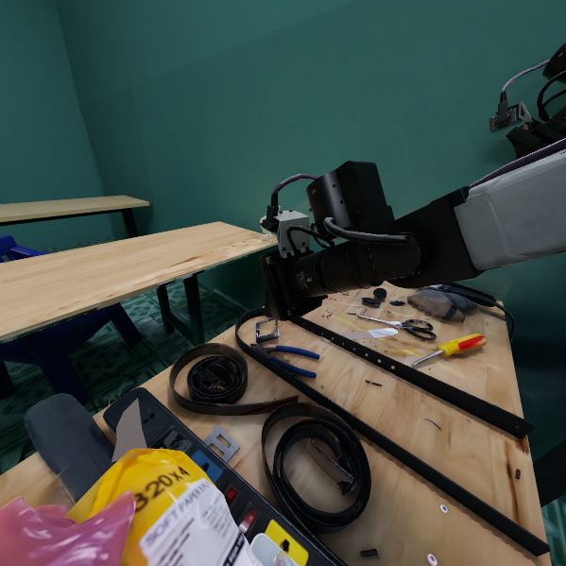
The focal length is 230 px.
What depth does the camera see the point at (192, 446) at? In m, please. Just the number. 0.238
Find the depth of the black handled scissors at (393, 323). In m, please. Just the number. 0.539
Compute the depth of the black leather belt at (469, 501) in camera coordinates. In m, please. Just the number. 0.249
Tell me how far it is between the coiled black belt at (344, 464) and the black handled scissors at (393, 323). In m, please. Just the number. 0.356
